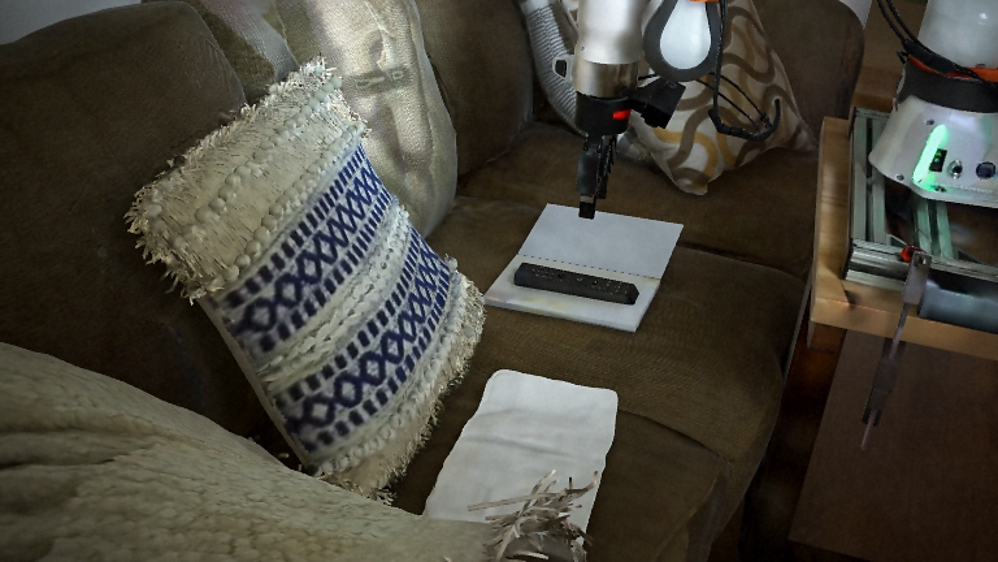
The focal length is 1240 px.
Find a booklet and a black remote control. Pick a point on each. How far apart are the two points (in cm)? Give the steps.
Booklet: at (629, 251), depth ≈ 190.7 cm
Black remote control: at (534, 275), depth ≈ 180.7 cm
Difference across the image ≈ 15.3 cm
Depth difference = 190.7 - 180.7 = 10.0 cm
Distance = √(difference across the image² + depth difference²) = √(15.3² + 10.0²) = 18.3 cm
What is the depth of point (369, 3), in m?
1.848
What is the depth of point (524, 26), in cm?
229.6
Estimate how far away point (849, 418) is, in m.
2.505
